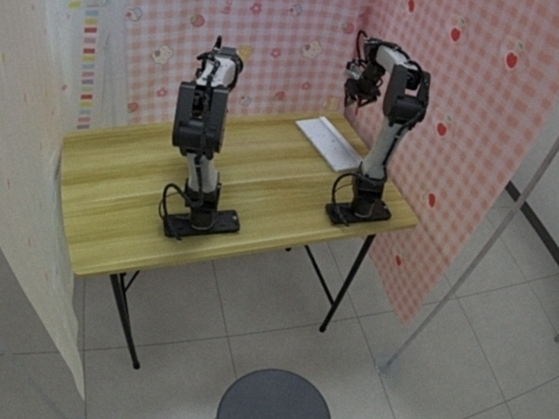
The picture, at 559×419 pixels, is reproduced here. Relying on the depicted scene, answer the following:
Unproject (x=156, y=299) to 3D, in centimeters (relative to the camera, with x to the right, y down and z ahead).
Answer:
(-53.0, 38.7, 173.9)

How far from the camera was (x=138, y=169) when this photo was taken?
121.5cm

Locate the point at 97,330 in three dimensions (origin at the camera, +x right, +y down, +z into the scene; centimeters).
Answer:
(-74.7, 49.6, 157.7)

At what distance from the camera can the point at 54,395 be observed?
133.8 centimetres

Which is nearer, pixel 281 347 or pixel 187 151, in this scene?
pixel 187 151

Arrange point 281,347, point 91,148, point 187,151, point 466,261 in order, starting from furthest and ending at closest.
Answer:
point 466,261
point 281,347
point 91,148
point 187,151

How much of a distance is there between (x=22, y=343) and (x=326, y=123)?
1.50m

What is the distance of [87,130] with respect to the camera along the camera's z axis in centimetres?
131.0

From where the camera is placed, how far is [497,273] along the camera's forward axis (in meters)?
2.22

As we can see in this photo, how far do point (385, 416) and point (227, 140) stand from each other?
1.24 m

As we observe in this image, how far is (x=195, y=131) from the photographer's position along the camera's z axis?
75.1 centimetres

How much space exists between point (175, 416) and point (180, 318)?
43.2 centimetres

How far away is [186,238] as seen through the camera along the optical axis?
1.06 m

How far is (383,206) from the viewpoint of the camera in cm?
125.8

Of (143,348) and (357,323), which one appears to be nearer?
(143,348)

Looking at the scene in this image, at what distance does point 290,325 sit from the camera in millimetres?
1772

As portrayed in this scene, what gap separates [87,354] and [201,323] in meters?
0.50

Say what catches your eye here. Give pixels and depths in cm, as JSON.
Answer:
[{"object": "white keyboard", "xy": [331, 149], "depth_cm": 142.6}]
